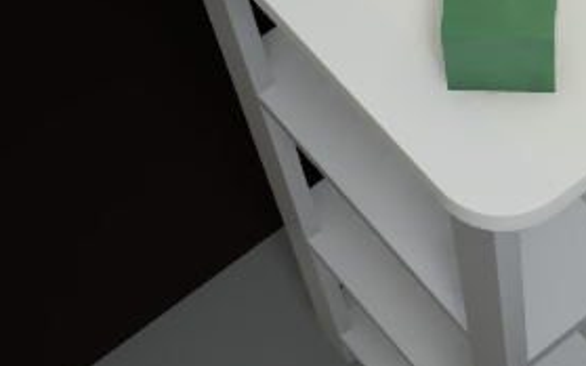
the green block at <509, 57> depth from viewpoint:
21.4 inches
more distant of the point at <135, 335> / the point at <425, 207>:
The point at <135, 335>
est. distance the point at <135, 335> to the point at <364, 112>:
24.2 inches
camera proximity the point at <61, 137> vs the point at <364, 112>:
The point at <364, 112>
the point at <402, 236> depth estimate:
29.6 inches
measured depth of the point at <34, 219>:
47.6 inches
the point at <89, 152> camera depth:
48.4 inches
